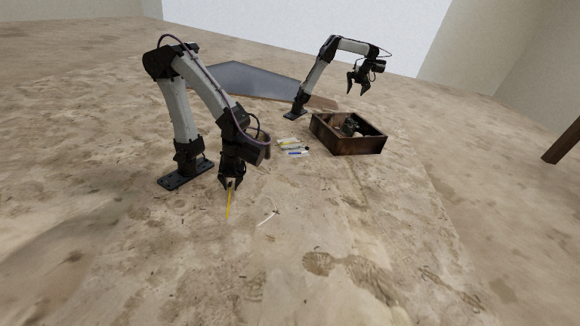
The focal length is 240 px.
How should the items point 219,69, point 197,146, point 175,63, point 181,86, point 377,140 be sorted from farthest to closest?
1. point 219,69
2. point 377,140
3. point 197,146
4. point 181,86
5. point 175,63

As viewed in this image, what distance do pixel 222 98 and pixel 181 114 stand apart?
0.161 m

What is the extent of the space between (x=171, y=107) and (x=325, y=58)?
0.857 m

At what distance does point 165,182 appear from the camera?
0.779 metres

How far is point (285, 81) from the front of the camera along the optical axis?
1955 millimetres

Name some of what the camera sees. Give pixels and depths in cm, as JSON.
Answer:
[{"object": "brown open box", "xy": [356, 147], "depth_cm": 115.9}]

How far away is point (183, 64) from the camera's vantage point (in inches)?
23.80

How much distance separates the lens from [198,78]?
24.19 inches

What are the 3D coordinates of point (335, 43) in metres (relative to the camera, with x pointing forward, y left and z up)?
(1.214, -0.232, 0.607)

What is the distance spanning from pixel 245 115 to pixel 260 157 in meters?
0.123

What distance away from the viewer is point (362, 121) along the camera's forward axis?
132.1cm

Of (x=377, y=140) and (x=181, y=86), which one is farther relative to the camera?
(x=377, y=140)

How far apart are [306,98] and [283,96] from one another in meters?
0.313

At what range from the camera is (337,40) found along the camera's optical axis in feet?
3.962

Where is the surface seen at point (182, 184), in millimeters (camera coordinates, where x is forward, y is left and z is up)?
(805, 362, -72)

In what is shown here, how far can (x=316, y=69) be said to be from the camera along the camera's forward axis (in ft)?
4.262

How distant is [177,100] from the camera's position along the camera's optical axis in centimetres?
68.5

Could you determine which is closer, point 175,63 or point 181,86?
point 175,63
